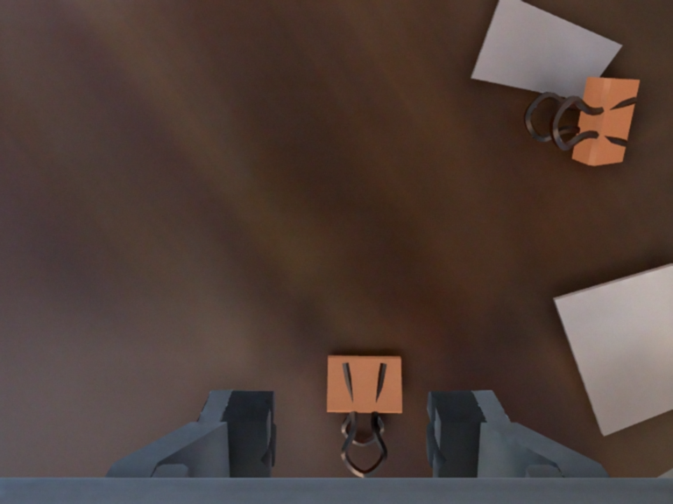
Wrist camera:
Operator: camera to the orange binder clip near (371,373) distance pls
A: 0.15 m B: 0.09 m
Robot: A: 0.15 m
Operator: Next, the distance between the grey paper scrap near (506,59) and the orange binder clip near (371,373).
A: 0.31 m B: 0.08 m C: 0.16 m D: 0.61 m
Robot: B: 0.08 m
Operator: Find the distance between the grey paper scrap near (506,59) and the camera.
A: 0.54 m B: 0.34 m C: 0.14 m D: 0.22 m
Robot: C: 0.14 m
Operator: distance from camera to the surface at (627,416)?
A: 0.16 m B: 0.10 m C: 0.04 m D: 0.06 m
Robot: A: 0.16 m
